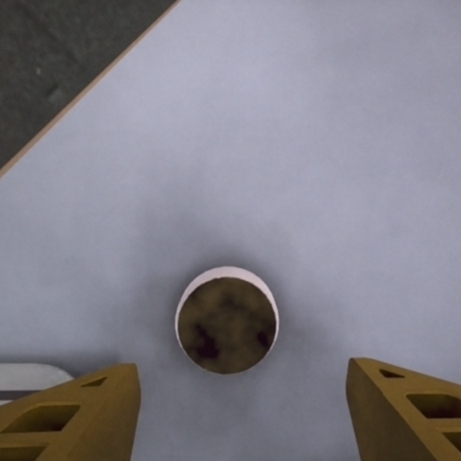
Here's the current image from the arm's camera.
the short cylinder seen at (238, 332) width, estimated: 0.03 m.
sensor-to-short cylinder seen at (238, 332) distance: 0.11 m.
